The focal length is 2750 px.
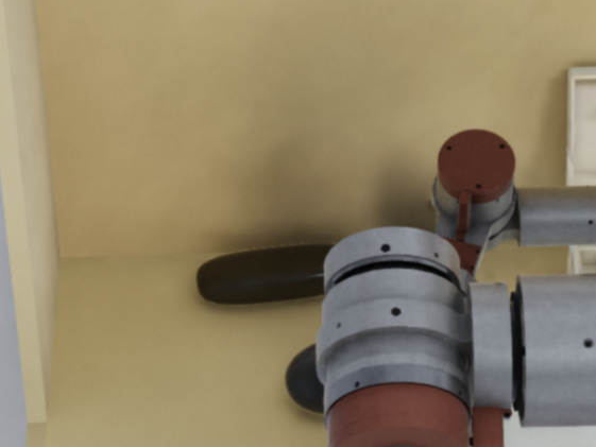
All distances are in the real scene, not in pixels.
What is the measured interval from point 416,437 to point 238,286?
0.881 metres

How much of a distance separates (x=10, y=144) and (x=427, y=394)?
26.60 inches

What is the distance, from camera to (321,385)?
2.498 m

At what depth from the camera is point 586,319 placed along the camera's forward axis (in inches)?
70.78

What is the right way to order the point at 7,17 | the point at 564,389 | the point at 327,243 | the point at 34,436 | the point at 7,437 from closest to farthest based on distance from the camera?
the point at 564,389 → the point at 7,17 → the point at 34,436 → the point at 327,243 → the point at 7,437

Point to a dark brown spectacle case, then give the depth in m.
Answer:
[305, 264], 2.652 m

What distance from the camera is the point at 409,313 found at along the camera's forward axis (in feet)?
5.907

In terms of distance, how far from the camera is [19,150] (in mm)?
2352

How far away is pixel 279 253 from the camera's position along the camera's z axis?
8.745 feet

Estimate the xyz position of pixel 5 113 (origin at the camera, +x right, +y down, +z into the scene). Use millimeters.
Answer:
(-247, -93, 2320)

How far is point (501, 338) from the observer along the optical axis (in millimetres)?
1799

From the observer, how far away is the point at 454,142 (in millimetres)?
2331

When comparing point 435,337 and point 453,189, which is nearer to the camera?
point 435,337

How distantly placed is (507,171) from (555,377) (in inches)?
21.25

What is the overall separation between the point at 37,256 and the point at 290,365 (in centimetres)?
25.3

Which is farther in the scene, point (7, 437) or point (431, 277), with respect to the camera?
point (7, 437)

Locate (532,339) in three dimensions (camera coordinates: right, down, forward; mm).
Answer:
(153, 76, 1794)

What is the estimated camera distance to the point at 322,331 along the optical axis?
1.830 m
